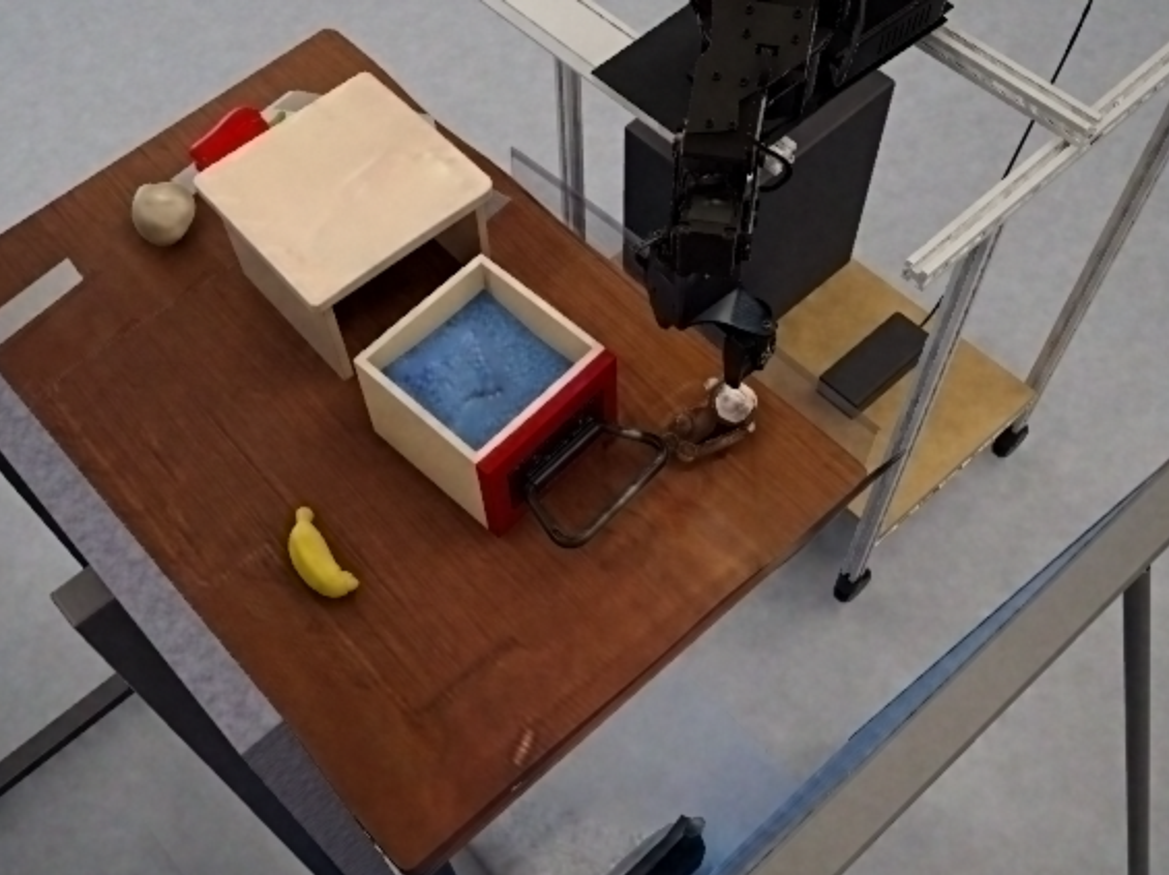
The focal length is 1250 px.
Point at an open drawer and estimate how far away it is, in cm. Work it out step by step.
Location: (561, 439)
Endpoints: (405, 315), (624, 506)
Span in pixels = sqrt((624 - 405)^2 + (506 - 315)^2) = 291 px
Real span ≈ 18.7 cm
Depth = focal length * real span / span in pixels = 1250 * 18.7 / 291 = 80.3 cm
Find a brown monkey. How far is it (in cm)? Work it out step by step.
Location: (698, 429)
Endpoints: (679, 458), (747, 387)
Span in pixels = sqrt((747 - 679)^2 + (458 - 387)^2) = 98 px
Real span ≈ 6.7 cm
Depth = focal length * real span / span in pixels = 1250 * 6.7 / 98 = 85.5 cm
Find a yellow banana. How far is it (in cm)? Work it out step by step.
Location: (323, 567)
Endpoints: (295, 527), (340, 595)
Span in pixels = sqrt((340 - 295)^2 + (595 - 527)^2) = 82 px
Real span ≈ 5.5 cm
Depth = focal length * real span / span in pixels = 1250 * 5.5 / 82 = 83.8 cm
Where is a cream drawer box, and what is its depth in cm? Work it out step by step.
Location: (367, 170)
Endpoints: (258, 289), (440, 132)
Span in pixels = sqrt((440 - 258)^2 + (289 - 132)^2) = 240 px
Real span ≈ 17.5 cm
Depth = focal length * real span / span in pixels = 1250 * 17.5 / 240 = 91.1 cm
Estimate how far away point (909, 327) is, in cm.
149.0
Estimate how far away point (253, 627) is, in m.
0.803
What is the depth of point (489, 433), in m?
0.818
